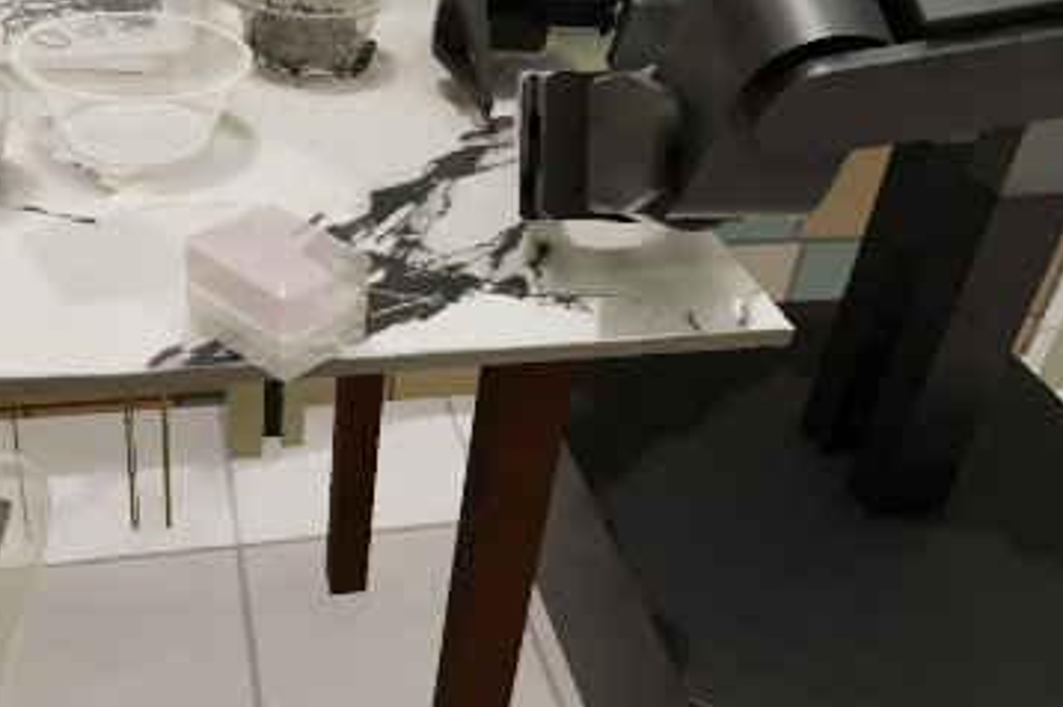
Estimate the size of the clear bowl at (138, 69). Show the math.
Real size ≈ 9.6 cm
Edges: (33, 87), (236, 87)
Apparent size = 236 - 33 = 203 px
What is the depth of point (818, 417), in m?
1.20
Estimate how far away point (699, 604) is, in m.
1.00
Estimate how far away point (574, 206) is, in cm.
51.9
